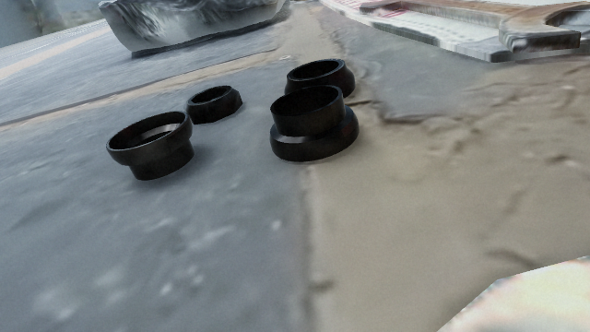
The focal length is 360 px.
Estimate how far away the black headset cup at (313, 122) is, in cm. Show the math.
Real span ≈ 3.6 cm
Opposite edges: (269, 135), (353, 111)
Apparent span = √((353 − 269)² + (135 − 111)²) = 87 px
Depth = focal length × real span ÷ apparent span = 360 × 3.6 ÷ 87 = 14.9 cm
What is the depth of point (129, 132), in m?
0.175
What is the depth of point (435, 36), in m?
0.223
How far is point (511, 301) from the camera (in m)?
0.064
